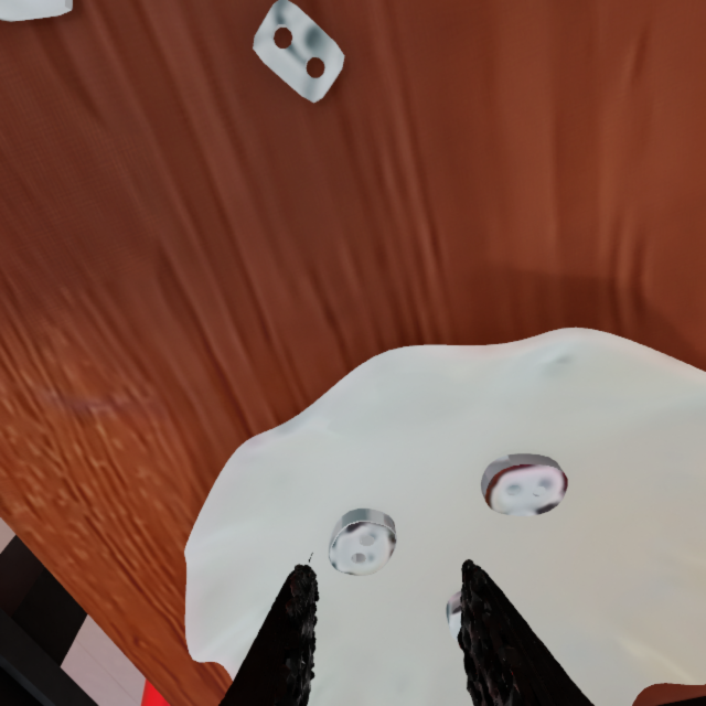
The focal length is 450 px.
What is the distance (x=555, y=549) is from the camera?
166 millimetres

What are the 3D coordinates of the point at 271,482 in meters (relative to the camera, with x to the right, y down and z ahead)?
(-0.024, 0.038, 0.131)

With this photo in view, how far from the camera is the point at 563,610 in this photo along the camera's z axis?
7.04 inches

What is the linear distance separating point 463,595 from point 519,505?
61mm

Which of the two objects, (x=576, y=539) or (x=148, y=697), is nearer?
(x=576, y=539)

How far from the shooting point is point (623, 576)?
0.168 m

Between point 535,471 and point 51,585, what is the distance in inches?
10.00

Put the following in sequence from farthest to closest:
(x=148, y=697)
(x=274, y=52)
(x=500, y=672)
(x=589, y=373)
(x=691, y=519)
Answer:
1. (x=148, y=697)
2. (x=691, y=519)
3. (x=589, y=373)
4. (x=274, y=52)
5. (x=500, y=672)

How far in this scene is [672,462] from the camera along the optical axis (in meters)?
0.137

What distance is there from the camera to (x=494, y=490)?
14.4 centimetres

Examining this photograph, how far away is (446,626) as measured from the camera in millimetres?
183

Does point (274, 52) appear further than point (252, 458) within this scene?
No

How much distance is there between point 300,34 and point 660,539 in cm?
18.8

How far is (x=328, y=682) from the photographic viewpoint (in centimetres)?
17.8

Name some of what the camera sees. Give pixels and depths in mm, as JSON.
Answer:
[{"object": "loose white component", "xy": [289, 18], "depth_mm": 93}, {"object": "white oval component", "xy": [543, 479], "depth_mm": 143}]

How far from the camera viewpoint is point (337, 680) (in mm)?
179

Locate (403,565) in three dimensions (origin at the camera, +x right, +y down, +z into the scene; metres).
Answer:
(0.019, 0.079, 0.166)

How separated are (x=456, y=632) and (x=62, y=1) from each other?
222 mm
